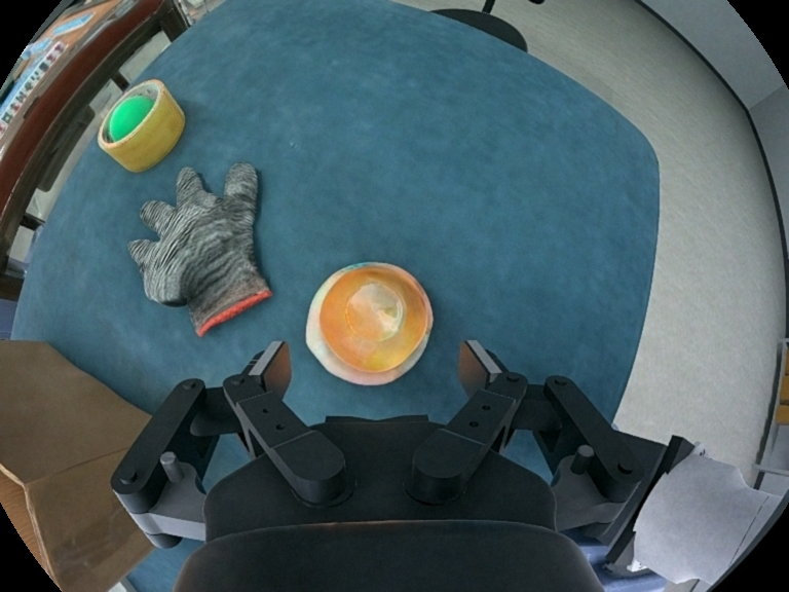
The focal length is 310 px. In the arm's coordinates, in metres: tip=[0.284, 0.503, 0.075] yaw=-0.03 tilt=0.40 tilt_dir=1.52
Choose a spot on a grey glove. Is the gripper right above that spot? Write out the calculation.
Grey glove: at (216, 250)
Where the gripper would land: (374, 353)
Gap right in the picture ≈ -0.119 m
Gap up in the picture ≈ 0.070 m
Picture right, in the arm's axes = (cos(yaw), sin(yaw)) = (cos(-0.03), sin(-0.03)) = (1.000, -0.030)
Picture up, in the arm's axes = (-sin(yaw), cos(yaw)) = (0.030, 1.000)
Move = gap right × picture right + gap up × picture up = -0.119 × (1.000, -0.030) + 0.070 × (0.030, 1.000) = (-0.117, 0.074) m
Target = tip + move = (0.284, 0.503) + (-0.117, 0.074) = (0.167, 0.577) m
Distance to move = √((-0.117)² + 0.074²) = 0.138 m
Lined up (within 0.02 m)? 0.138 ≥ 0.02, so no
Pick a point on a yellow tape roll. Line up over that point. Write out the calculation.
Yellow tape roll: at (151, 143)
Where the gripper would land: (374, 353)
Gap right in the picture ≈ -0.223 m
Gap up in the picture ≈ 0.185 m
Picture right, in the arm's axes = (cos(yaw), sin(yaw)) = (cos(-0.03), sin(-0.03)) = (1.000, -0.030)
Picture up, in the arm's axes = (-sin(yaw), cos(yaw)) = (0.030, 1.000)
Move = gap right × picture right + gap up × picture up = -0.223 × (1.000, -0.030) + 0.185 × (0.030, 1.000) = (-0.217, 0.192) m
Target = tip + move = (0.284, 0.503) + (-0.217, 0.192) = (0.067, 0.695) m
Distance to move = √((-0.217)² + 0.192²) = 0.290 m
Lined up to begin with (within 0.02 m)? 0.290 ≥ 0.02, so no
